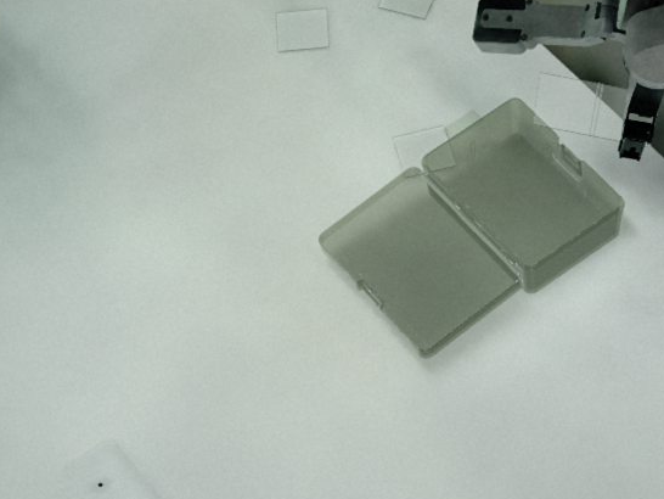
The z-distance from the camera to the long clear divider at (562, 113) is 7.1 feet.
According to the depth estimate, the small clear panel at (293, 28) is 7.9 feet from the camera.
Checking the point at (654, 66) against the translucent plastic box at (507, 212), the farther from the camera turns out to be the translucent plastic box at (507, 212).
